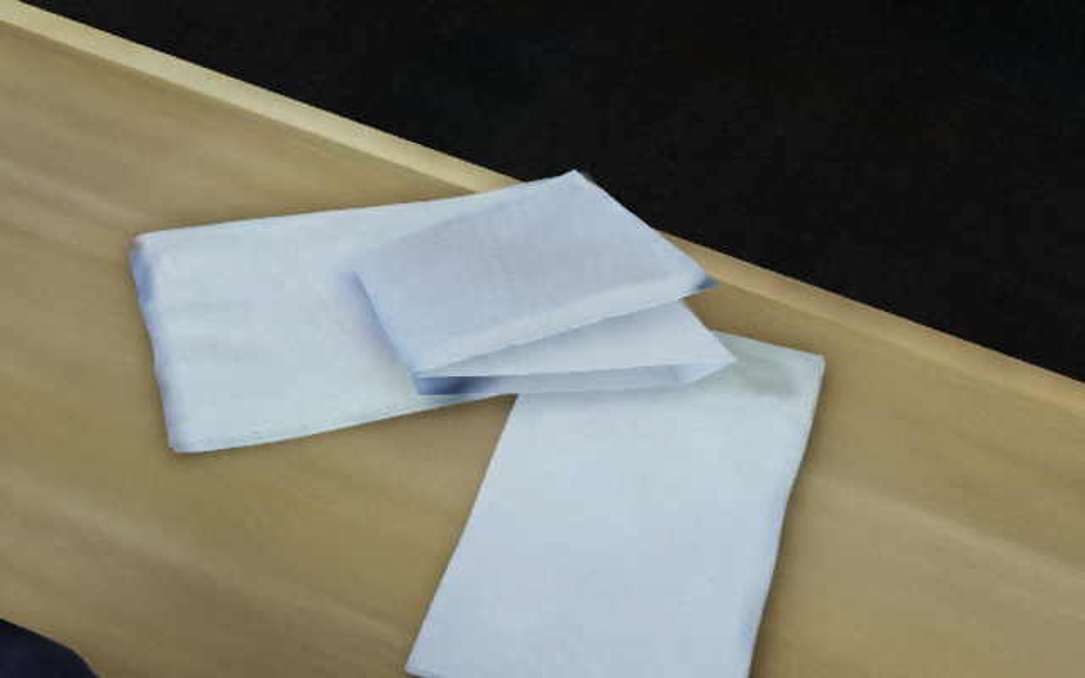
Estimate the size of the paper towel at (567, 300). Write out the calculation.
Actual size ≈ 11.3 cm
Edges: (403, 363), (686, 255)
Apparent size = √((686 - 403)² + (363 - 255)²) = 303 px
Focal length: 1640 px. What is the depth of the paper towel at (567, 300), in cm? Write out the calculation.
Distance = focal length · actual size / apparent size = 1640 · 11.3 / 303 = 61.2 cm
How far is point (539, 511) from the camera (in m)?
0.594
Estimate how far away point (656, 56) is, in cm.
208.1
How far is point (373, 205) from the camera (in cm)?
70.9
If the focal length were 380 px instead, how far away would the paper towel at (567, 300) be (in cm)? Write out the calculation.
Distance = focal length · actual size / apparent size = 380 · 11.3 / 303 = 14.2 cm
